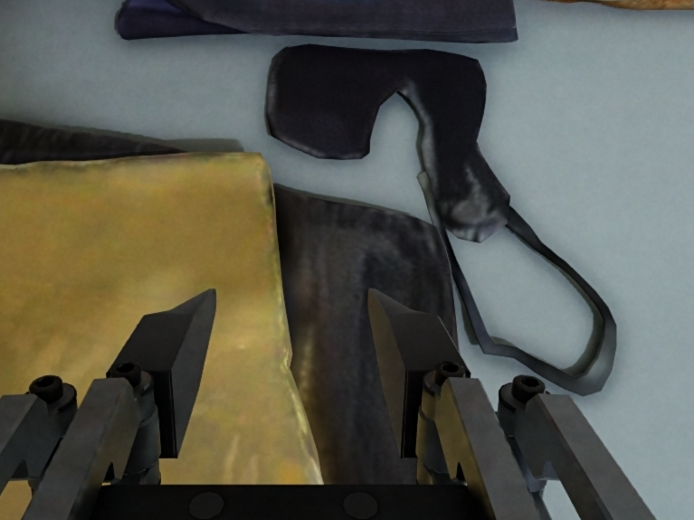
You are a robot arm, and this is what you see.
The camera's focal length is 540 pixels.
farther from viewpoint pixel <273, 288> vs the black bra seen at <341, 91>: the black bra seen at <341, 91>
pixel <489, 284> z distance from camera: 9.3 inches
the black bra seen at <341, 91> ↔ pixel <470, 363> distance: 5.3 inches
